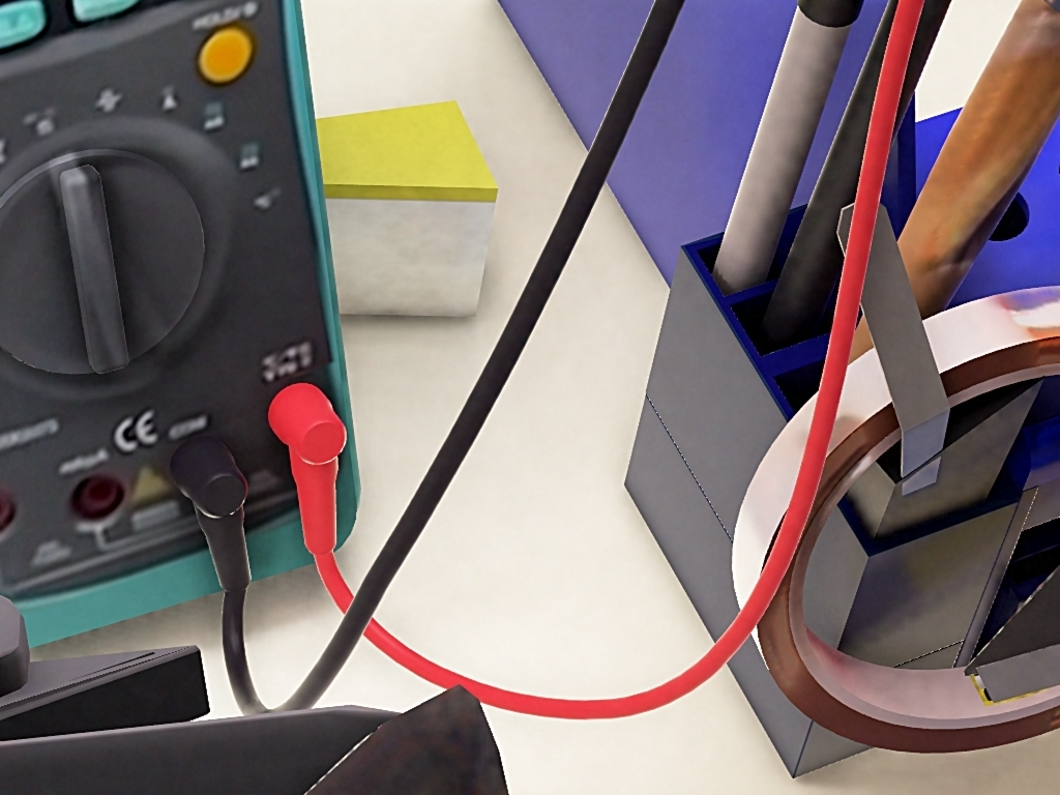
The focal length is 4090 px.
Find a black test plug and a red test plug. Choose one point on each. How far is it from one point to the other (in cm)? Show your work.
Black test plug: pixel (195, 467), depth ≈ 68.5 cm
Red test plug: pixel (312, 448), depth ≈ 68.6 cm
Offset across the image ≈ 2.0 cm
Depth offset = 68.6 - 68.5 = 0.1 cm
Distance = √(offset across the image² + depth offset²) = √(2.0² + 0.1²) = 2.0 cm
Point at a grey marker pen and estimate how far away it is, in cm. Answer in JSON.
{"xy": [796, 86], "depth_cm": 64.5}
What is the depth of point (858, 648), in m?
0.680
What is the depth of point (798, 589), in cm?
64.7
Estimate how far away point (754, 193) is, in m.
0.665
